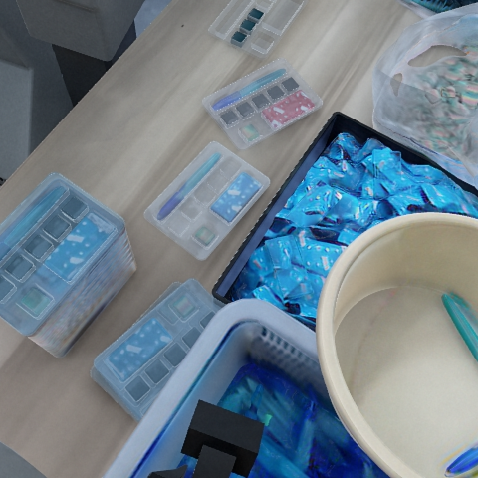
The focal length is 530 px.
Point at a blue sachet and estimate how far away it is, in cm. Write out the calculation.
Location: (274, 252)
Endpoints: (278, 237), (298, 296)
Span in the image = √((298 − 278)² + (296 − 237)²) = 62 px
Physical span ≈ 7.2 cm
Depth = focal length × physical span ÷ span in the image = 530 × 7.2 ÷ 62 = 61.5 cm
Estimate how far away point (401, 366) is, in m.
0.523
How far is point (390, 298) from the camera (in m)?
0.557
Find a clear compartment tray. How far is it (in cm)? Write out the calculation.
Location: (180, 210)
Endpoints: (179, 174), (236, 223)
Span in the image = √((236 − 179)² + (223 − 174)²) = 75 px
Physical span ≈ 10.5 cm
Depth = focal length × physical span ÷ span in the image = 530 × 10.5 ÷ 75 = 74.2 cm
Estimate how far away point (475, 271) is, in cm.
53.1
